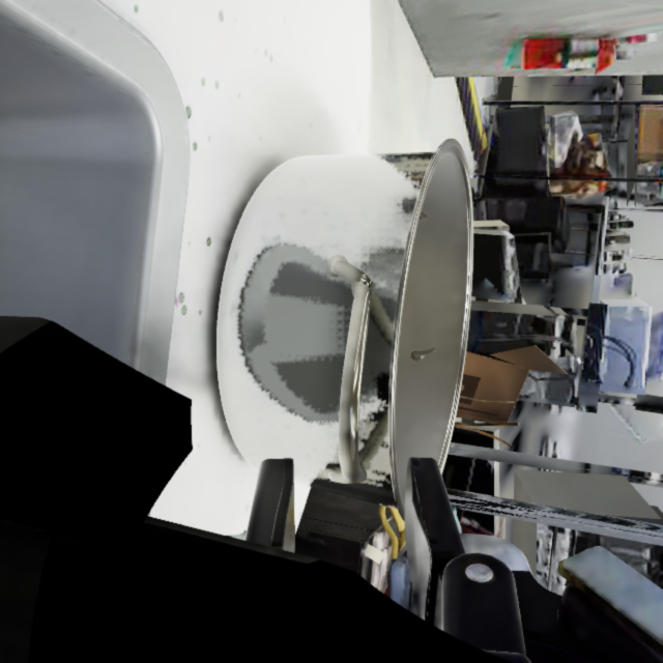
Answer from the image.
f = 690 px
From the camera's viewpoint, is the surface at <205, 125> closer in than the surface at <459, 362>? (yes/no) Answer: yes
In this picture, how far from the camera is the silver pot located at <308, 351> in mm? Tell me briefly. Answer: Around 193 mm.
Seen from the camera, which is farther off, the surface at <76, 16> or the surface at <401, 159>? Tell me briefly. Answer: The more distant is the surface at <401, 159>.
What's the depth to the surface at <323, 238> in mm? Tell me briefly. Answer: 197 mm from the camera.
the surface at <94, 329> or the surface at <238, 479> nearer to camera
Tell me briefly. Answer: It looks like the surface at <94, 329> is nearer.
